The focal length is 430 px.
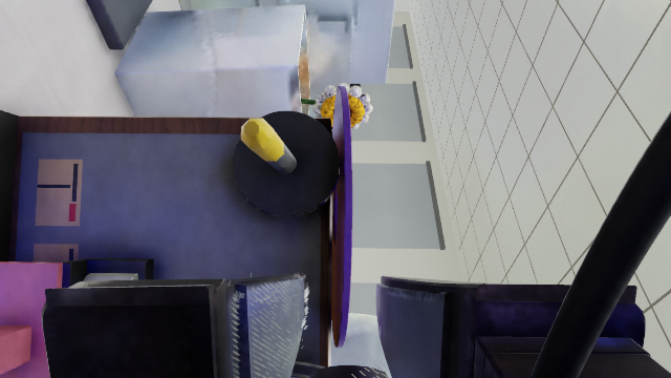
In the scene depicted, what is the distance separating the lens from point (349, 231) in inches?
6.24

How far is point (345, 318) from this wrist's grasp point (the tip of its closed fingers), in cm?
3.6

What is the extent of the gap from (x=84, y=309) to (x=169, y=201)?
0.131m

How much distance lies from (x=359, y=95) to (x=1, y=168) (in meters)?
0.223

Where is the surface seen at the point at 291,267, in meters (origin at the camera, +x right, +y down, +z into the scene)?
(-0.019, 0.035, 0.189)

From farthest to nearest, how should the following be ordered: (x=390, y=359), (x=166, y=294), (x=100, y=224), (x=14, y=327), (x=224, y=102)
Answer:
(x=224, y=102) → (x=100, y=224) → (x=14, y=327) → (x=390, y=359) → (x=166, y=294)

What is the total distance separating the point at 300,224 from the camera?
0.191m

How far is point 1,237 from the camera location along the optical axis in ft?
0.613

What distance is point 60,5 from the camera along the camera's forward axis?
23.6 cm

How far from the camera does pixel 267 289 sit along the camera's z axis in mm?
89

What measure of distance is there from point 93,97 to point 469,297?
27.5 centimetres

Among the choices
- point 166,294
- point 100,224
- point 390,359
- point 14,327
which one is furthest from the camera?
point 100,224

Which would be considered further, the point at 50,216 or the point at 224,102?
the point at 224,102

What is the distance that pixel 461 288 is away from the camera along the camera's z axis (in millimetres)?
72

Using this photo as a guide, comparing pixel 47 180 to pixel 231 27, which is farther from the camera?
pixel 231 27

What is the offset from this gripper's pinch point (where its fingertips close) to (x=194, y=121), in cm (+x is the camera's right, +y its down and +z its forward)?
(-6.6, -6.0, 5.2)

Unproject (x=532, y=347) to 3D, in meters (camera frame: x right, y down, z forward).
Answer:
(0.029, 0.024, 0.064)

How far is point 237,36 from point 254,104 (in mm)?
51

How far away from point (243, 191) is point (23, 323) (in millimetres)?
99

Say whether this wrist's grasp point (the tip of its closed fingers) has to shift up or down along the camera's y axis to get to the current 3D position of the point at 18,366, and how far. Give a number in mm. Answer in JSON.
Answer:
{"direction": "down", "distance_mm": 40}

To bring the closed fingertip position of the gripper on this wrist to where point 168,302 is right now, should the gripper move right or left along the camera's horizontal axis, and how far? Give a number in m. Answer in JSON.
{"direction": "left", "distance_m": 0.027}

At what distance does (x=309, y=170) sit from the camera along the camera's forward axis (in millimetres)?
176

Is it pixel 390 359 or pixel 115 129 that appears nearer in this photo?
pixel 390 359

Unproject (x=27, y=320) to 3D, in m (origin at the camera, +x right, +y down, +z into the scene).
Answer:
(-0.120, 0.051, 0.167)

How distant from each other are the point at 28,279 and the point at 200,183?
0.246 ft

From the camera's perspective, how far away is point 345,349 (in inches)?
18.69

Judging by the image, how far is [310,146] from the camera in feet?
0.580
